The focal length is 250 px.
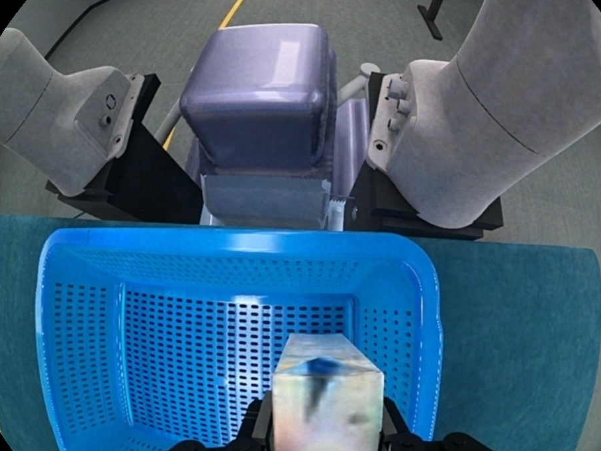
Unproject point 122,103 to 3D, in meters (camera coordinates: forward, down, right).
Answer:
(0.285, -0.185, -0.268)

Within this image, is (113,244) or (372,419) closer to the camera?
(372,419)

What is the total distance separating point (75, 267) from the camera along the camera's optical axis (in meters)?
0.182

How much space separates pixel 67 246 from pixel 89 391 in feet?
0.544

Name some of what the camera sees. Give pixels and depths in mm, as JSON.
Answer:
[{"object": "blue plastic basket", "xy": [162, 271], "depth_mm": 192}]

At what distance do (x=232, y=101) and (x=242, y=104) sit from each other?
0.013 m

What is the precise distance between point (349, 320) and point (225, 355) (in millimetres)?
130

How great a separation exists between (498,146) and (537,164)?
42 mm

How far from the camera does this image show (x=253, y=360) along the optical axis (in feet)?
0.729

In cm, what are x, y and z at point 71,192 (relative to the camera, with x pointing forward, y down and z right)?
(25.4, -5.0, -32.5)

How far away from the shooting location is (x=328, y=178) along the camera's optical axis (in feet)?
1.468

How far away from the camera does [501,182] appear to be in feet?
0.512

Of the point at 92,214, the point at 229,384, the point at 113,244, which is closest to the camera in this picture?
the point at 113,244

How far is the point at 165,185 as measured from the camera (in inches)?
17.15

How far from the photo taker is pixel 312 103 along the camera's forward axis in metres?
0.283

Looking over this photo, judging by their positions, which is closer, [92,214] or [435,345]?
[435,345]

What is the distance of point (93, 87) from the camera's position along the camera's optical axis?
21.7 centimetres

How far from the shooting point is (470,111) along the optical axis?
5.15 inches
